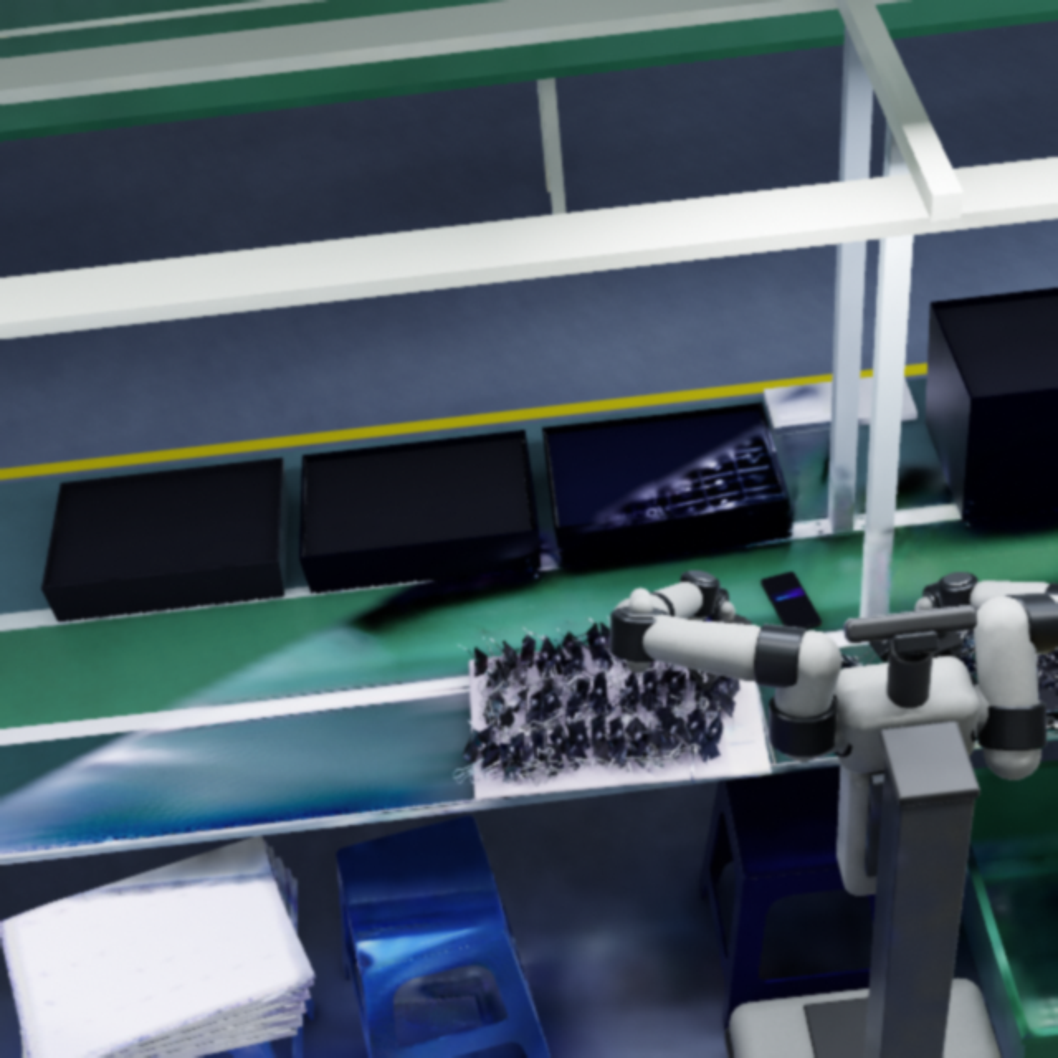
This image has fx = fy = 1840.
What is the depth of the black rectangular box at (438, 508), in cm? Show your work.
True span ≈ 47.4 cm
Endpoints: (300, 524), (535, 498)
Apparent span = √((535 − 300)² + (524 − 498)²) = 236 px
Distance from the camera = focal length × true span / apparent span = 1840 × 47.4 / 236 = 369.6 cm
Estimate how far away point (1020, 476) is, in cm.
347.1
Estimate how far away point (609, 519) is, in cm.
349.7
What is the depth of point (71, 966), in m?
3.099
